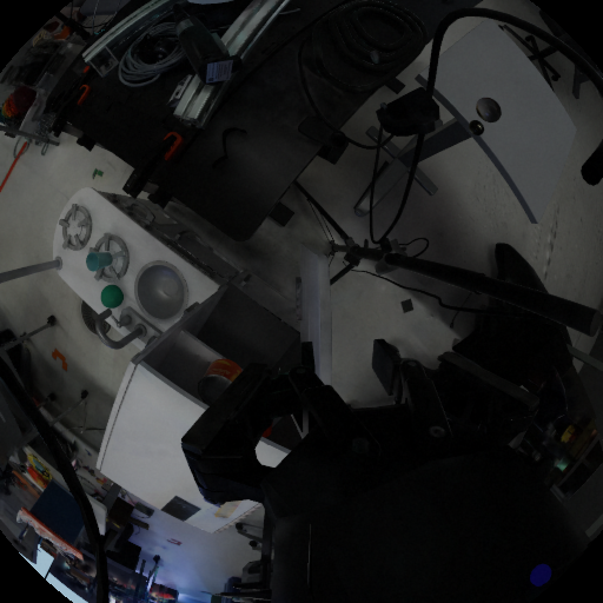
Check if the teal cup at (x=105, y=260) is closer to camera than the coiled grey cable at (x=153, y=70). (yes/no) no
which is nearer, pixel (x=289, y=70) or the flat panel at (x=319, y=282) the flat panel at (x=319, y=282)
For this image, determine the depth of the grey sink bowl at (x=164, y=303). 66.2 centimeters
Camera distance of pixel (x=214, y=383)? 38.2 centimeters
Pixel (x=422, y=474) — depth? 3.6 centimeters
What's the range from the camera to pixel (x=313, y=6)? 23.1 centimeters
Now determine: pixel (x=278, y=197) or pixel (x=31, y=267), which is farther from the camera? pixel (x=31, y=267)
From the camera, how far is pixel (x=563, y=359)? 77.3 centimeters
